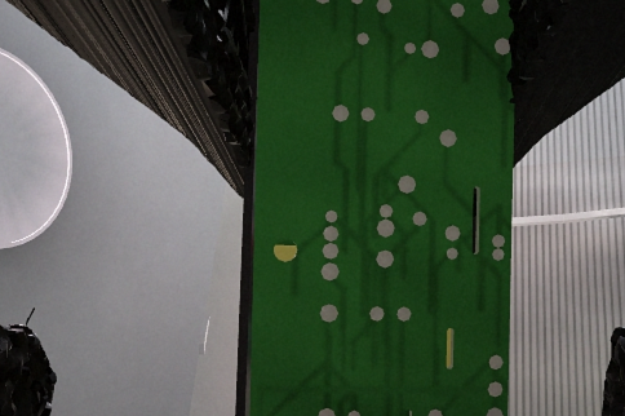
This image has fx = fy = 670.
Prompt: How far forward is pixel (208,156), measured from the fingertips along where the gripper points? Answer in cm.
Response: 2.7 centimeters in the pointing direction.

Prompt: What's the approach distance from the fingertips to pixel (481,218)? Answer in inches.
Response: Around 0.2 inches to go.

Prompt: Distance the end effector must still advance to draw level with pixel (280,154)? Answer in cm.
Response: 0.8 centimeters along the approach axis.

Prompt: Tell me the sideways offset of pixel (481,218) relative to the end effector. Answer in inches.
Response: It's 0.9 inches to the right.

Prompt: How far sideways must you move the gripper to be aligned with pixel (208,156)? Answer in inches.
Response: Best guess: 0.8 inches to the left.

